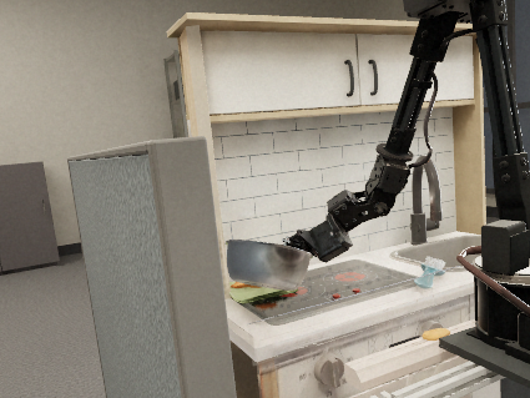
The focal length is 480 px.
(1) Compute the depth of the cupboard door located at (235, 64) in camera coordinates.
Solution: roughly 75.1 centimetres
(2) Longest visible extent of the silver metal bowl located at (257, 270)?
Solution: roughly 10.6 centimetres
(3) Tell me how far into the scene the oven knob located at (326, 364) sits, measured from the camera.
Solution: roughly 61.7 centimetres
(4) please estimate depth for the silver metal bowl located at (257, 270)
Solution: roughly 59.4 centimetres
